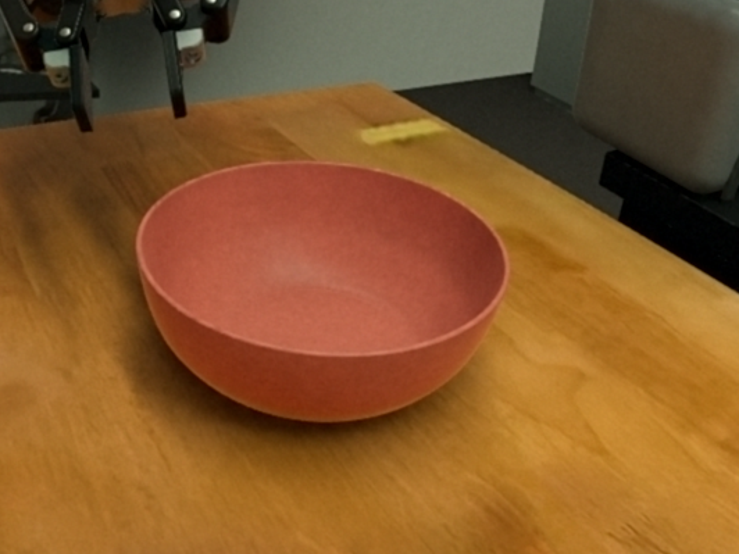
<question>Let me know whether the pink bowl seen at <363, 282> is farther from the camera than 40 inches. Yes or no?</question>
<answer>No</answer>
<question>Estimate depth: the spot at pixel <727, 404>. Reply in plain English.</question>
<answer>The depth of the spot at pixel <727, 404> is 14.7 inches.</answer>
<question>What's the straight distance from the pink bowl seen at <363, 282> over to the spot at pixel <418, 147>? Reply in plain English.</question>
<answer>The spot at pixel <418, 147> lies at a distance from the pink bowl seen at <363, 282> of about 8.5 inches.</answer>
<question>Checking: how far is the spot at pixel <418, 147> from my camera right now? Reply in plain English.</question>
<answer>The spot at pixel <418, 147> appears at a camera distance of 24.1 inches.</answer>
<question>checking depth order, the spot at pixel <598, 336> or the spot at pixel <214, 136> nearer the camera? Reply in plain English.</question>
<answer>Checking the spot at pixel <598, 336> against the spot at pixel <214, 136>, the one with less depth is the spot at pixel <598, 336>.</answer>
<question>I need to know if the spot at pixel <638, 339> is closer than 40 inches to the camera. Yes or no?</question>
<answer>Yes</answer>
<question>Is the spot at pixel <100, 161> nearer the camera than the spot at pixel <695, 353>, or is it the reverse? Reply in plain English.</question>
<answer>In this photo, of the spot at pixel <100, 161> and the spot at pixel <695, 353>, the one closer to the camera is the spot at pixel <695, 353>.</answer>
